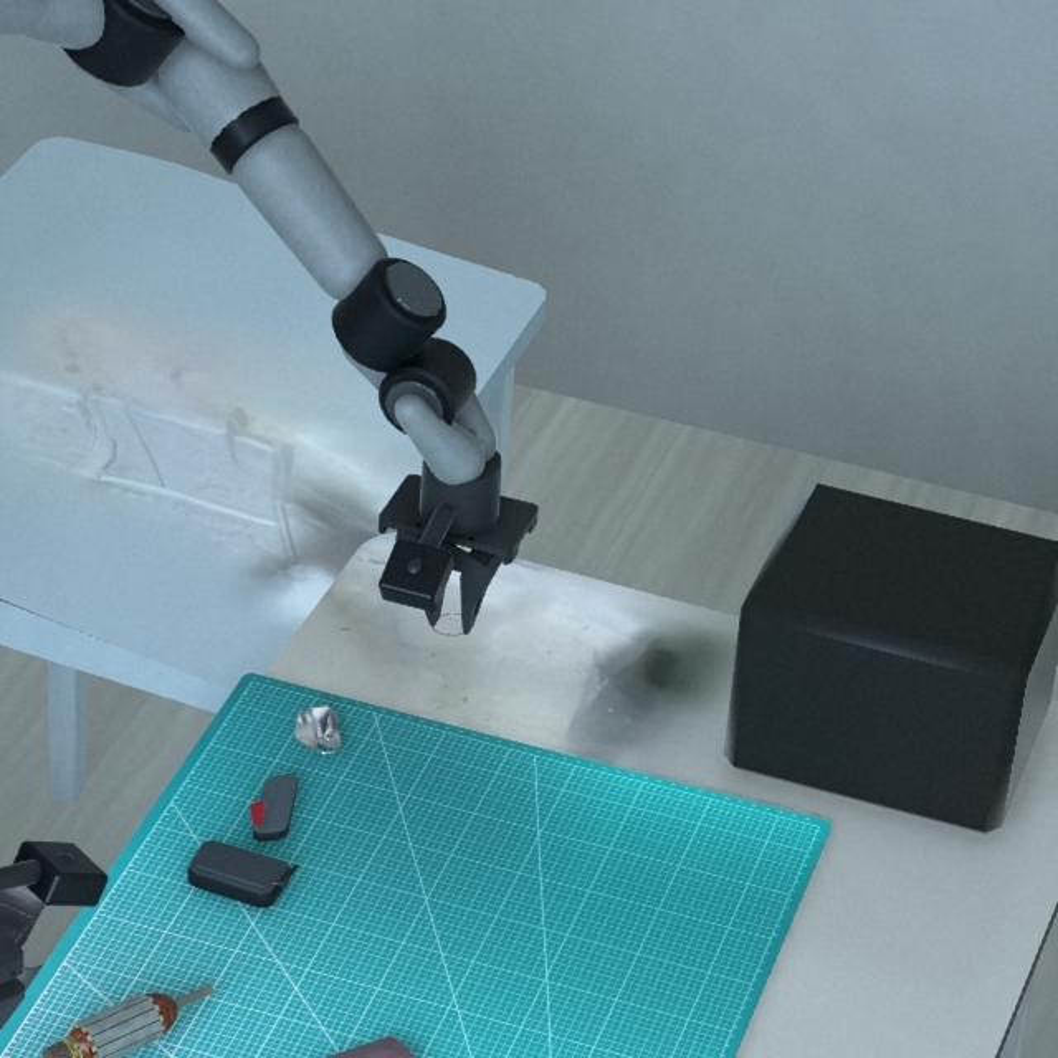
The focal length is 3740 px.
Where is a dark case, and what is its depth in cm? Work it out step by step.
Pixel: (890, 663)
Endpoints: (859, 801), (931, 511)
Apparent size = sqrt((931 - 859)^2 + (801 - 511)^2) = 299 px
Physical size: about 21.9 cm
Depth = focal length * physical size / apparent size = 3740 * 21.9 / 299 = 273.9 cm
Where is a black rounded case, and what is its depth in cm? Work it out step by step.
Pixel: (219, 860)
Endpoints: (192, 859), (285, 888)
Apparent size = sqrt((285 - 192)^2 + (888 - 859)^2) = 97 px
Physical size: about 6.7 cm
Depth = focal length * physical size / apparent size = 3740 * 6.7 / 97 = 258.3 cm
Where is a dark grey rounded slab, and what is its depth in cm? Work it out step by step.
Pixel: (280, 807)
Endpoints: (253, 802), (292, 810)
Apparent size = sqrt((292 - 253)^2 + (810 - 802)^2) = 40 px
Physical size: about 2.8 cm
Depth = focal length * physical size / apparent size = 3740 * 2.8 / 40 = 261.8 cm
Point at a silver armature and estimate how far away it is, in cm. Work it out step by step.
Pixel: (121, 1020)
Endpoints: (119, 1003), (139, 1047)
Apparent size = sqrt((139 - 119)^2 + (1047 - 1003)^2) = 48 px
Physical size: about 3.1 cm
Depth = focal length * physical size / apparent size = 3740 * 3.1 / 48 = 241.5 cm
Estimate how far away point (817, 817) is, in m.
2.640
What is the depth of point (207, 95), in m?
2.616
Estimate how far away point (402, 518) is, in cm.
267.6
